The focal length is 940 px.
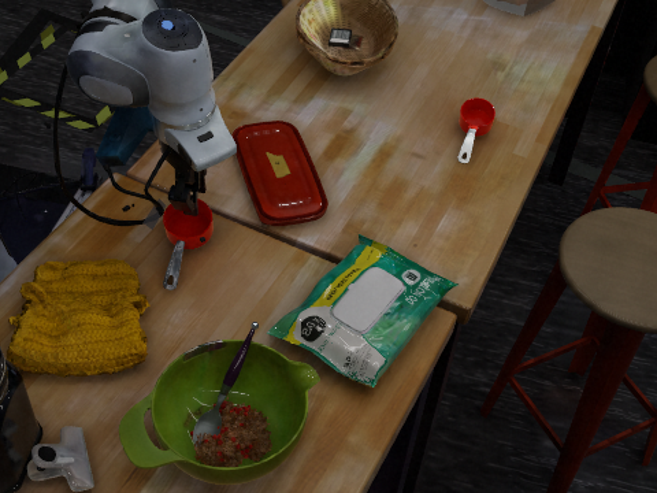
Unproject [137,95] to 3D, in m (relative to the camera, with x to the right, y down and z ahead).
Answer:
(-0.236, -0.187, 1.170)

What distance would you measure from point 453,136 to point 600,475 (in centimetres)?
110.4

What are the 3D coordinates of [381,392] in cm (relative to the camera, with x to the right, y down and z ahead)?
(7.1, 19.7, 126.4)

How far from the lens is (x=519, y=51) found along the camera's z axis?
72.23 inches

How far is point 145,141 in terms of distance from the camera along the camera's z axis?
3042 millimetres

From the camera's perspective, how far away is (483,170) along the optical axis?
158.8 cm

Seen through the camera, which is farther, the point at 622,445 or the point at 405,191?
the point at 622,445

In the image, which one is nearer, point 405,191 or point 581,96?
point 405,191

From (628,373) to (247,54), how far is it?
4.654 ft

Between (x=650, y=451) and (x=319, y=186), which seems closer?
(x=319, y=186)

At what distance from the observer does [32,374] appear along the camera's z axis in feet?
4.090

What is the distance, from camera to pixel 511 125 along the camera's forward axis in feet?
5.498

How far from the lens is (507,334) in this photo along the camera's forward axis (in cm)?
258.8

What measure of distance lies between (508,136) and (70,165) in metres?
1.710

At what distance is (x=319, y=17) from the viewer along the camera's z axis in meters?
1.791

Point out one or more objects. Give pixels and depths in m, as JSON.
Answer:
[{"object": "red lid", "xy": [282, 182], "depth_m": 1.513}, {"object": "stool", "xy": [623, 292], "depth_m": 1.839}, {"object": "yellow knitted cloth", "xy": [93, 336], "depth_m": 1.241}, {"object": "green bowl", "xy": [181, 396], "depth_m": 1.196}]

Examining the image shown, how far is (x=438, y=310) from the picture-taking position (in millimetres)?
1372

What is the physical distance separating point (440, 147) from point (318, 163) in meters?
0.219
